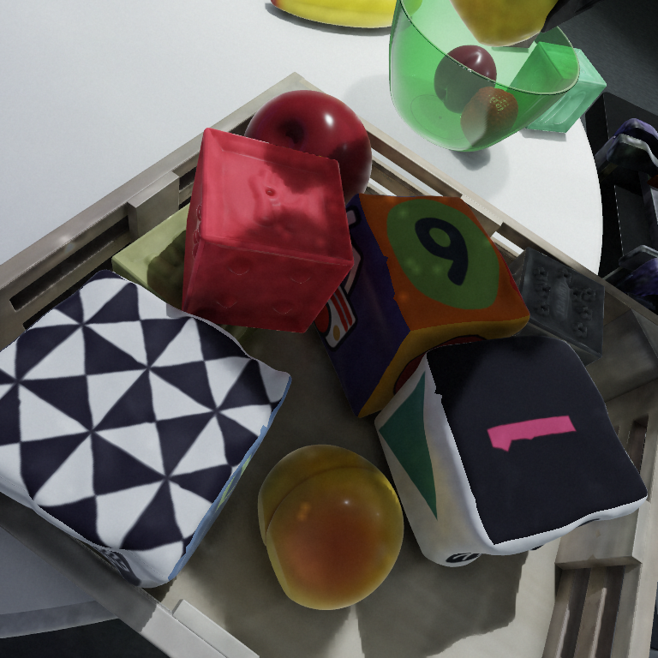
**Question:** Is the breadth of the round fruit at pixel 354,539 smaller than 8.9 centimeters?
A: Yes B: No
**Answer:** A

**Question:** how far is it the patterned cube at pixel 128,414 to the round fruit at pixel 354,539
A: 3.9 centimeters B: 2.6 centimeters C: 8.8 centimeters D: 5.9 centimeters
**Answer:** C

